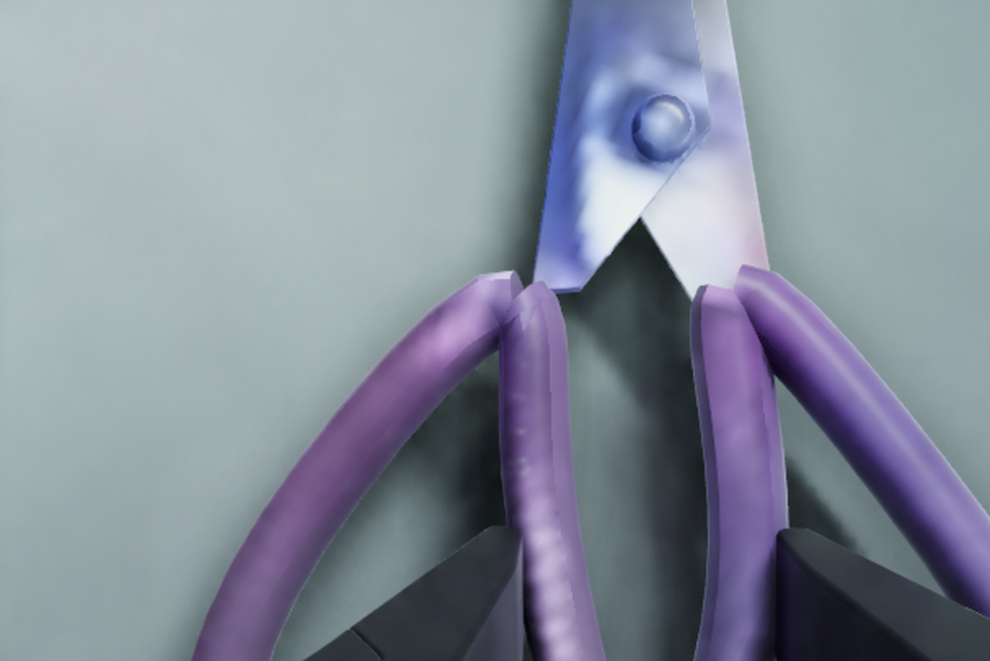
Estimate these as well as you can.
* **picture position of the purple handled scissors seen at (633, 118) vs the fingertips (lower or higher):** Higher.
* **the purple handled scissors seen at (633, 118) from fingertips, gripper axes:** 0.0 cm to the right, then 5.2 cm up, then 1.9 cm forward.
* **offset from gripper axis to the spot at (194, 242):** 5.9 cm to the left, then 3.5 cm up.
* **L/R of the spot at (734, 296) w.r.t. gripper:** Right.
